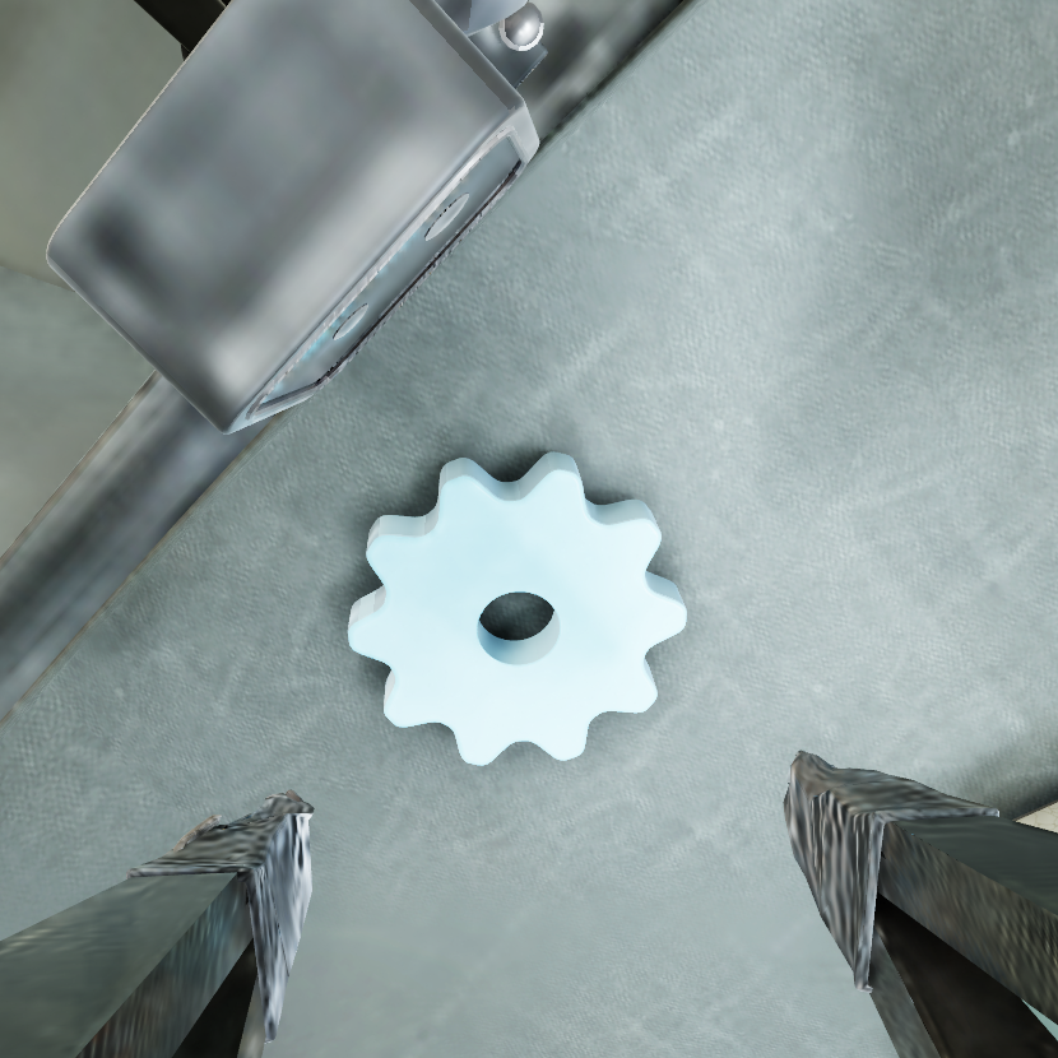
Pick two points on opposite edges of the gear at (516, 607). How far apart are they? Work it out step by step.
Physical size: about 5.2 cm
Edge pixels: (350, 616), (681, 600)
Size in the image = sqrt((681 - 350)^2 + (616 - 600)^2) = 331 px
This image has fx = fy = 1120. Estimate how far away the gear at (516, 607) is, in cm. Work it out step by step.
Distance = focal length * physical size / size in the image = 1120 * 5.2 / 331 = 17.6 cm
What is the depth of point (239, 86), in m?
0.104
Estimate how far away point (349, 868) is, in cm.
20.9
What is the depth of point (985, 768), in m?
0.201
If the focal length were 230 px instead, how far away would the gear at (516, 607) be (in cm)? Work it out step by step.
Distance = focal length * physical size / size in the image = 230 * 5.2 / 331 = 3.6 cm
